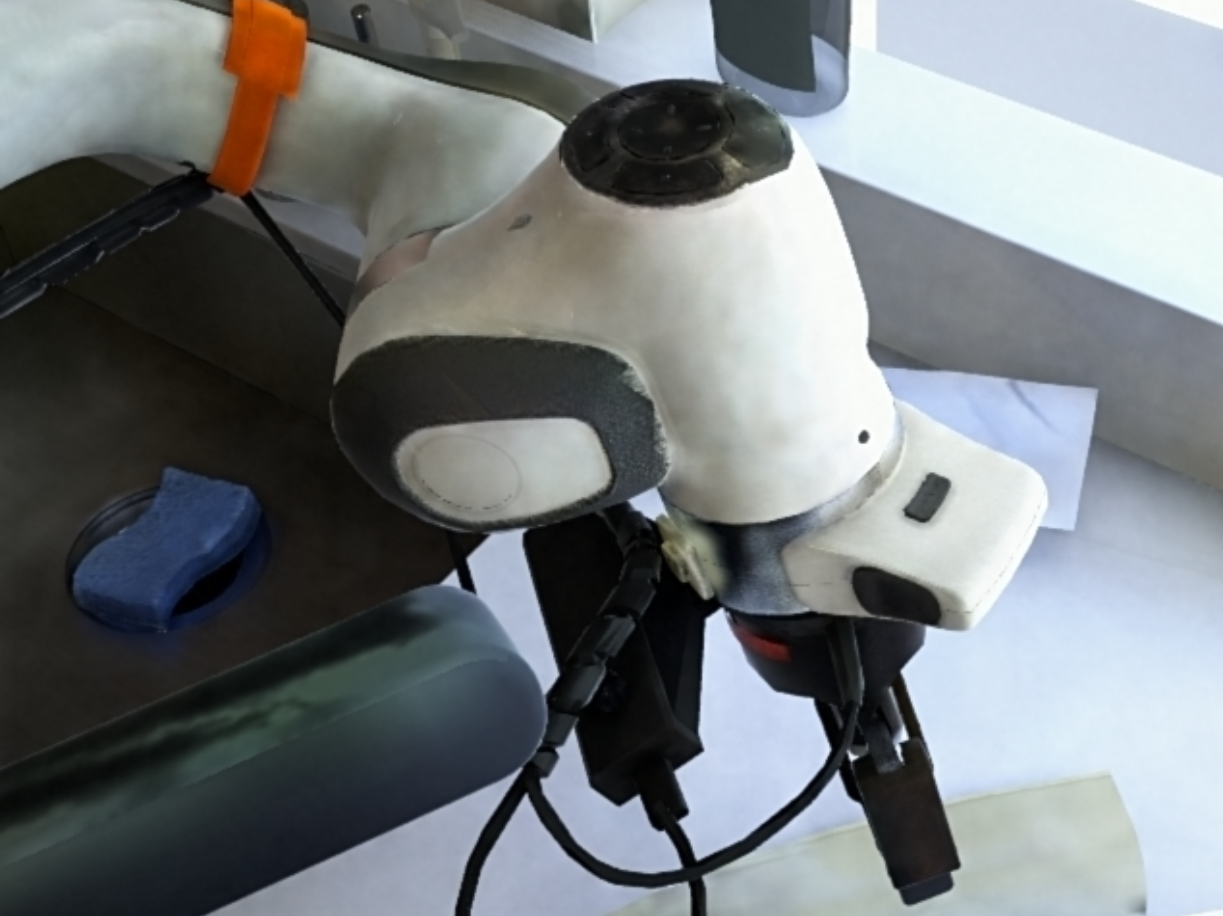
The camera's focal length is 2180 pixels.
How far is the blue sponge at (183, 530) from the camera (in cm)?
135.2
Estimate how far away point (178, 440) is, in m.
1.397
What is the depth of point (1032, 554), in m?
1.067
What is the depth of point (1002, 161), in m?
1.105
